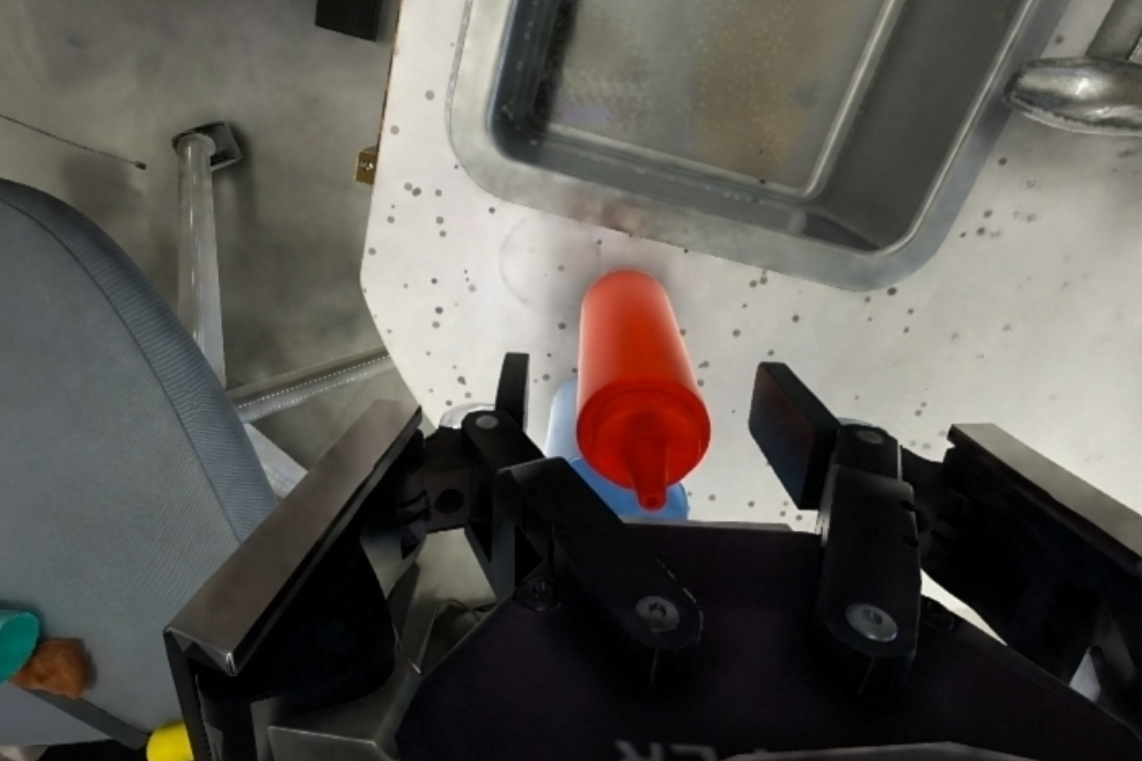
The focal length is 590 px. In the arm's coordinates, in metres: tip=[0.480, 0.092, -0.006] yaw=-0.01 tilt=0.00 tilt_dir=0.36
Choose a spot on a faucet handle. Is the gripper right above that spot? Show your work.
Faucet handle: at (1111, 96)
Spot straight below the gripper: (615, 299)
Error right in the image ~ 0.129 m
Error up in the image ~ 0.078 m
Image right, in the arm's axes = (cos(yaw), sin(yaw)) = (cos(-0.01), sin(-0.01)) = (1.000, -0.010)
Image up, in the arm's axes = (-sin(yaw), cos(yaw)) = (0.010, 1.000)
Move = error right * image right + error up * image up = 0.129 * (1.000, -0.010) + 0.078 * (0.010, 1.000) = (0.130, 0.077) m
New position = tip + move = (0.480, 0.092) + (0.130, 0.077) = (0.610, 0.169) m
Distance to move = sqrt(0.130**2 + 0.077**2) = 0.151 m
Lined up (within 0.02 m)? 0.151 >= 0.02, so no
